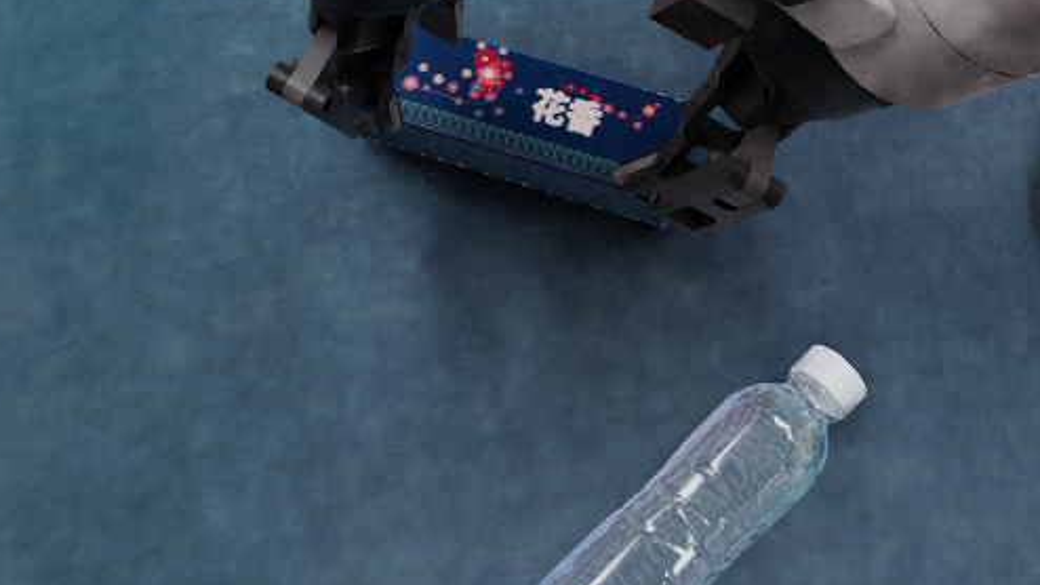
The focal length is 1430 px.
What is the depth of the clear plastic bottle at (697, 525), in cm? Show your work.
Real size: about 4.8 cm
Opposite edges: (651, 479), (732, 560)
Size in the image = sqrt((732 - 651)^2 + (560 - 479)^2) = 115 px
Depth = focal length * real size / size in the image = 1430 * 4.8 / 115 = 59.7 cm
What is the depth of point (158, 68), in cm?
73.5
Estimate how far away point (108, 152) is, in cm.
71.9
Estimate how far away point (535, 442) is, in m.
0.67
